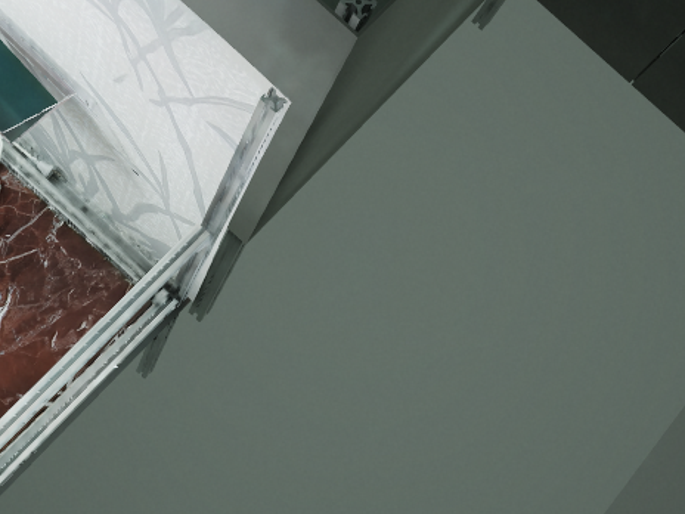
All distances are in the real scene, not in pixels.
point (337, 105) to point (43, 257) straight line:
0.7m
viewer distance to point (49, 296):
2.7m
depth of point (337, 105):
2.3m
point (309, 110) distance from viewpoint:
2.2m
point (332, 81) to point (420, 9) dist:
0.3m
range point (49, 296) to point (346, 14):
1.0m
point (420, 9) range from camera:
2.3m
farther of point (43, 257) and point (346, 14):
Point (43, 257)
